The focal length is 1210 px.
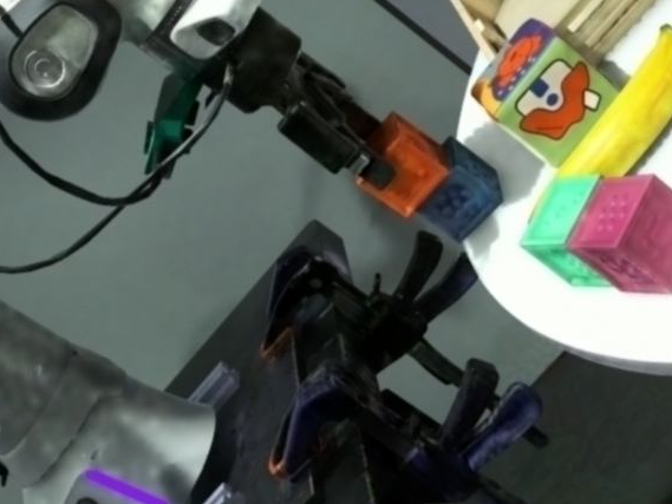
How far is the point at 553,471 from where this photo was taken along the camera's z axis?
6.644ft

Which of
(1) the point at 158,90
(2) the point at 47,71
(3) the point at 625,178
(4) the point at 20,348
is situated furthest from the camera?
(1) the point at 158,90

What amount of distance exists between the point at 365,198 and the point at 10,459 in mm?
1104

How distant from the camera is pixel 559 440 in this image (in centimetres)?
206.0

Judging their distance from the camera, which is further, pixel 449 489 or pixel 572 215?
pixel 449 489

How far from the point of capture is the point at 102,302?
204.3cm

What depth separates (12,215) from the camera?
1960 millimetres

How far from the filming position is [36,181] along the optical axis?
194.0 cm

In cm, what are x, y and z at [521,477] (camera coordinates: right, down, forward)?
(32.0, 38.9, 208.9)

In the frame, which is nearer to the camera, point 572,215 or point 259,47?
point 572,215

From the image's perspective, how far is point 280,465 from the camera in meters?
0.925

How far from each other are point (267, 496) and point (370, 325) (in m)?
0.218

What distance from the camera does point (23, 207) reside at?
195.6cm

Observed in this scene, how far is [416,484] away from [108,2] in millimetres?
425

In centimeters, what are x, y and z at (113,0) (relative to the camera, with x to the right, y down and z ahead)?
(-16.2, -18.4, 87.7)

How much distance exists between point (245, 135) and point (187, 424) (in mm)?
980

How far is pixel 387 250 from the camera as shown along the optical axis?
6.755 feet
